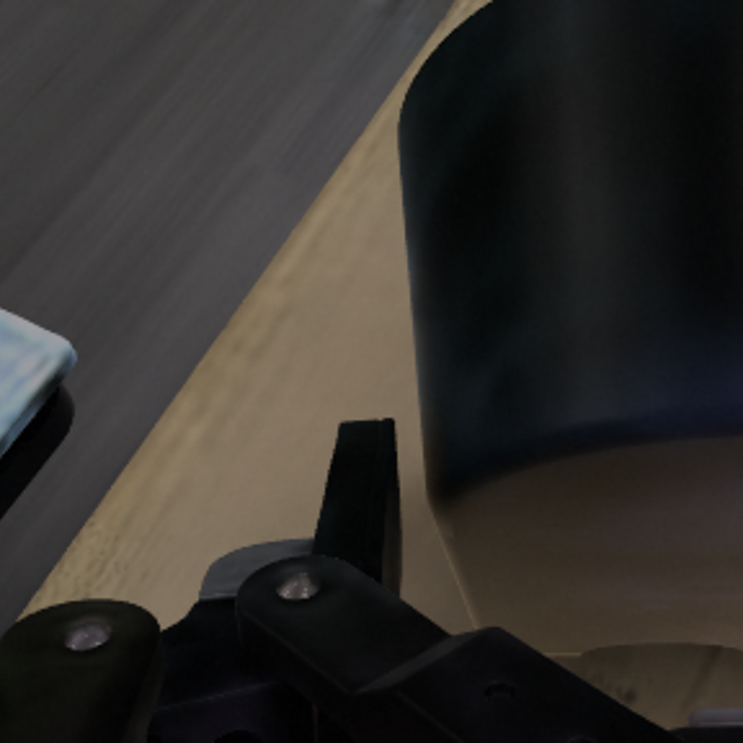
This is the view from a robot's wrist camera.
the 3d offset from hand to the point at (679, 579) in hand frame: 0.0 centimeters to the left; 3.0 centimeters down; 0.8 centimeters forward.
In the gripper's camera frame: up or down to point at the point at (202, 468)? Down.
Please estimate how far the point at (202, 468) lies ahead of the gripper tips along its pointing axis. 11.4 centimeters.
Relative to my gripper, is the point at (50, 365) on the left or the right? Left.
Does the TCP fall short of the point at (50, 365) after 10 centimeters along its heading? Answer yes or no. Yes.
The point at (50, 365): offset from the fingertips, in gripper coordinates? 19.7 centimeters to the left; 10.4 centimeters down; 28.0 centimeters forward.
